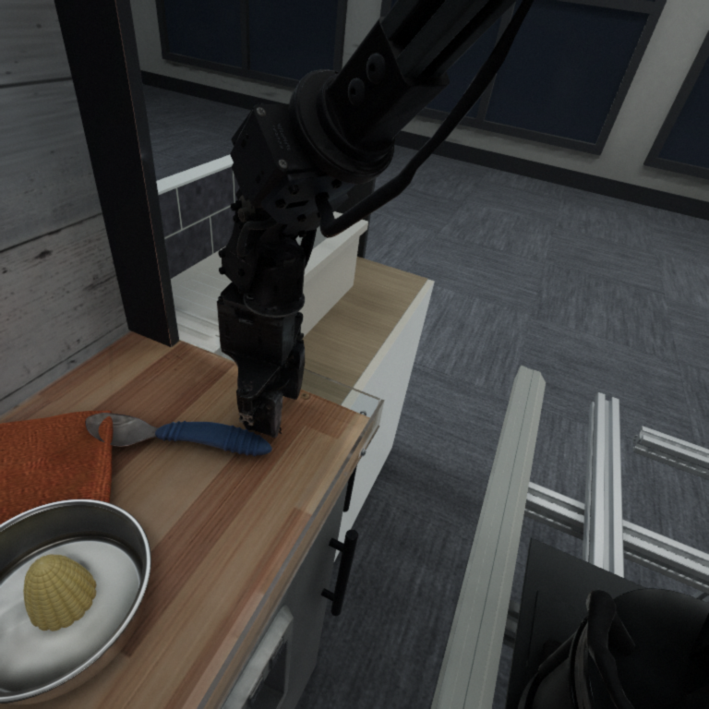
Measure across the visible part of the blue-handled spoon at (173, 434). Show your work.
True size ≈ 12.9 cm
Edge pixels: (86, 427), (269, 443)
Size in the image = √((269 − 86)² + (443 − 427)²) = 184 px
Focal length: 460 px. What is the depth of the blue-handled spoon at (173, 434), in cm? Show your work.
Depth = focal length × true size / size in the image = 460 × 12.9 / 184 = 32.2 cm
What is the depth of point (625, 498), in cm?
110.1
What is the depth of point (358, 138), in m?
0.181
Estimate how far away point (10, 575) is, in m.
0.256
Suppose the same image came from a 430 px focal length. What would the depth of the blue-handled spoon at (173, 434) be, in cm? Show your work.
Depth = focal length × true size / size in the image = 430 × 12.9 / 184 = 30.1 cm
